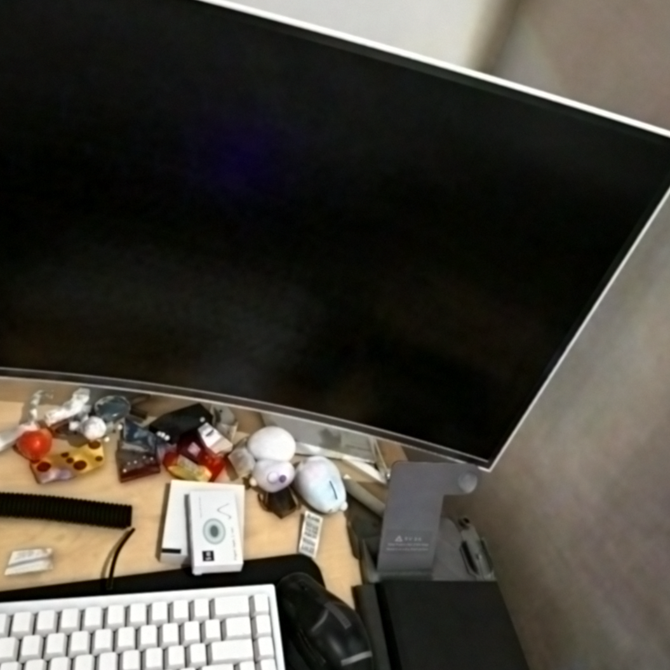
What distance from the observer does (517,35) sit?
2.730 ft

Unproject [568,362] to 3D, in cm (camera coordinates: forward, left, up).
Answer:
(74.4, -28.1, -3.4)

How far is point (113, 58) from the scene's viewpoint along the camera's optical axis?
0.47m

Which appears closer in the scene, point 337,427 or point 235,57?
point 235,57

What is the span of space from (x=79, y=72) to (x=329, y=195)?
229 millimetres

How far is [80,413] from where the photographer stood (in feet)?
2.37

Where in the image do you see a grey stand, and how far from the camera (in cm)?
[410, 525], 68.7 cm

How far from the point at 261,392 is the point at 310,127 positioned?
31.2 centimetres

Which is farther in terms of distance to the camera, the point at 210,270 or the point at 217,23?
the point at 210,270

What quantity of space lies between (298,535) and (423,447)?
0.18 meters

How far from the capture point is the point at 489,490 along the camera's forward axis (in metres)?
0.88

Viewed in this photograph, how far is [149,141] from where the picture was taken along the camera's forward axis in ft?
1.69

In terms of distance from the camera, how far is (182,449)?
2.430 ft

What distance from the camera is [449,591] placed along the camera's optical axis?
669 millimetres

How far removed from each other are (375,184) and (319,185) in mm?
50

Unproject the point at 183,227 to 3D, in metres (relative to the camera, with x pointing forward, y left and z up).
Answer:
(0.569, 0.143, 0.102)

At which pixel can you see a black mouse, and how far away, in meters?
[338, 652], 0.568 meters

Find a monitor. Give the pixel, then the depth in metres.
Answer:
(220,142), 0.522 metres

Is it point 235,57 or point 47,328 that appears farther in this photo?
point 47,328

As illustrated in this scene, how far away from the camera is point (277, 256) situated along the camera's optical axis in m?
0.59
